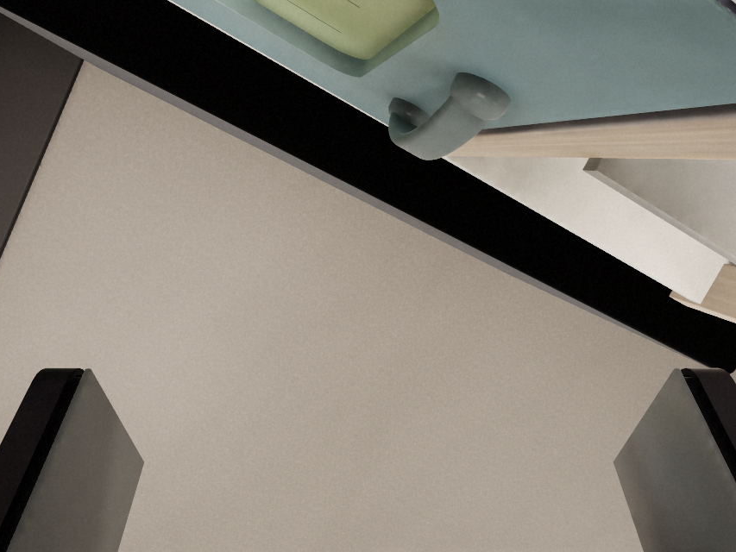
**Which sits in front relative to the camera, the point at (671, 67) or the point at (482, 504)?
[A] the point at (671, 67) [B] the point at (482, 504)**
[A]

**Can you tell how far the point at (463, 399) is from the camera?
[A] 35.6 in [B] 59.3 in**
[A]

**Range to the point at (68, 197)?
[A] 13.6 in [B] 28.4 in**
[B]

**Estimate how far from the lens the point at (242, 233) is.
[A] 30.6 in [B] 56.5 in**
[A]

